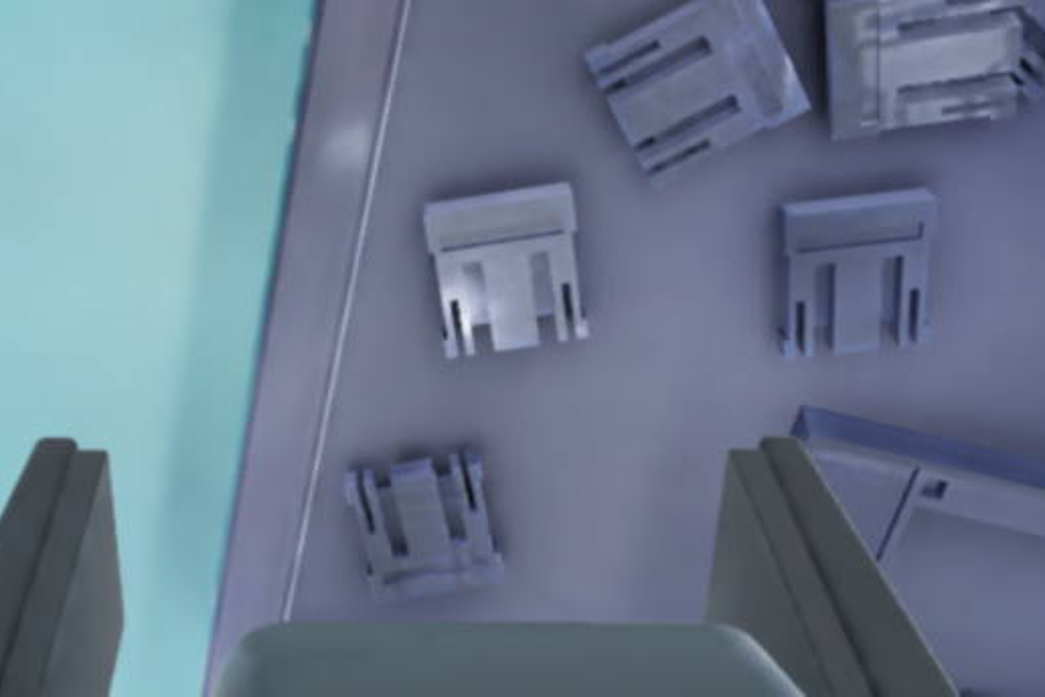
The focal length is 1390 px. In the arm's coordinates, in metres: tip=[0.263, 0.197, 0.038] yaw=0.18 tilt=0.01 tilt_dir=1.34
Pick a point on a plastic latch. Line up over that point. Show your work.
Plastic latch: at (843, 264)
Where the gripper would land: (402, 320)
Error right in the picture ≈ 0.055 m
Error up in the picture ≈ 0.010 m
Picture right, in the arm's axes = (cos(yaw), sin(yaw)) = (cos(0.18), sin(0.18)) = (0.984, 0.179)
Picture up, in the arm's axes = (-sin(yaw), cos(yaw)) = (-0.179, 0.984)
Move = error right × picture right + error up × picture up = 0.055 × (0.984, 0.179) + 0.010 × (-0.179, 0.984) = (0.052, 0.020) m
Goal = tip + move = (0.263, 0.197) + (0.052, 0.020) = (0.315, 0.217) m
Length of the move = √(0.052² + 0.020²) = 0.056 m
Lined up to begin with (within 0.02 m)? 0.056 ≥ 0.02, so no
